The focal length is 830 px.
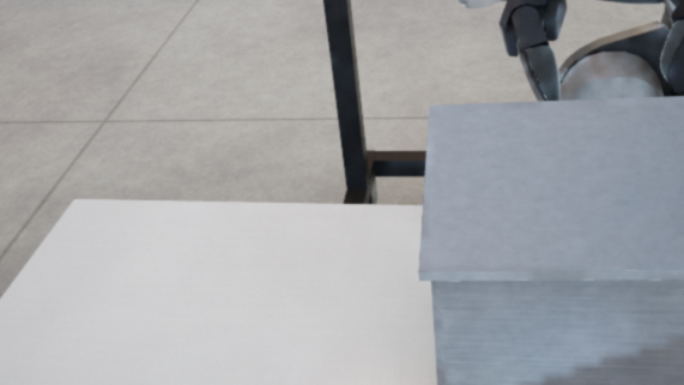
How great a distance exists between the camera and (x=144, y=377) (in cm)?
42.0

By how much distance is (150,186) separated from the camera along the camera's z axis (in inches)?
76.63

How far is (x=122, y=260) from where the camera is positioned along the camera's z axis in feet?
1.645

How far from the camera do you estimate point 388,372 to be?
15.93 inches

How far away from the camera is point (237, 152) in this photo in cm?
202.9

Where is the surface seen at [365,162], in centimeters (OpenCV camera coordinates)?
(4.6, -5.7, 159.6)

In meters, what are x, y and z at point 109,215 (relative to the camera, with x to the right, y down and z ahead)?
(-0.151, 0.015, 0.543)

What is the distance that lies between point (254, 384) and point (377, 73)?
1.941 metres

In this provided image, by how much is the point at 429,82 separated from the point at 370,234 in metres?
1.770

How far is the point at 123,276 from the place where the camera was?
1.604 feet

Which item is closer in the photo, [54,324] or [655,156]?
[655,156]

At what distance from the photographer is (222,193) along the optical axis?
188.9cm

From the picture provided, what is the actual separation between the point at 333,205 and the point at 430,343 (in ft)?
0.447

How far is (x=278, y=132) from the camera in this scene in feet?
6.855

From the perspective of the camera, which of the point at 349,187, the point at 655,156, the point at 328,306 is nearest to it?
the point at 655,156

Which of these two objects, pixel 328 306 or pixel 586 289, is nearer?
pixel 586 289

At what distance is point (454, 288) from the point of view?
29.3 cm

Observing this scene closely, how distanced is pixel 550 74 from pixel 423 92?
1.765m

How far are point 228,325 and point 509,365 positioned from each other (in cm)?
18.1

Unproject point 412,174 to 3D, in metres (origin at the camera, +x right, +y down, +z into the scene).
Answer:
(0.144, -0.036, 1.692)

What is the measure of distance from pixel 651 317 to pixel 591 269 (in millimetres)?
32

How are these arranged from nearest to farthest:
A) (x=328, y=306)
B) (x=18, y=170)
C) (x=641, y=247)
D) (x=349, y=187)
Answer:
(x=641, y=247)
(x=328, y=306)
(x=349, y=187)
(x=18, y=170)

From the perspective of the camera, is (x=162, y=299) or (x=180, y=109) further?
(x=180, y=109)
